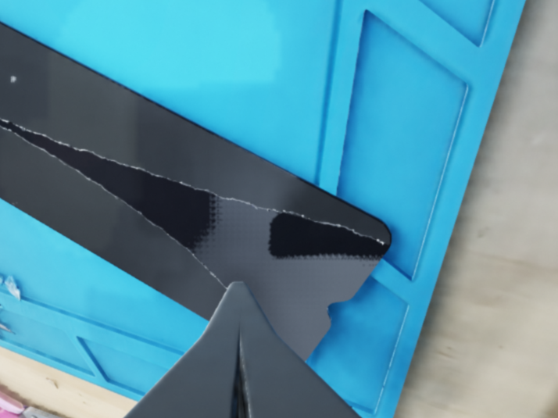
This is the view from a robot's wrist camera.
What's the left-right and up-down distance between where the gripper is pointing and point (83, 58) (inches)? Positive means right and up. (-1.8, +2.4)
From this vantage point, how far off is point (89, 352) (inches)? 7.5
How should I move, left or right, to get my gripper in line with point (89, 352)? left
What distance is point (323, 175) from the robot's fingertips (inches)? 1.7
How much distance separates the camera from point (83, 58) (inches)? 4.7
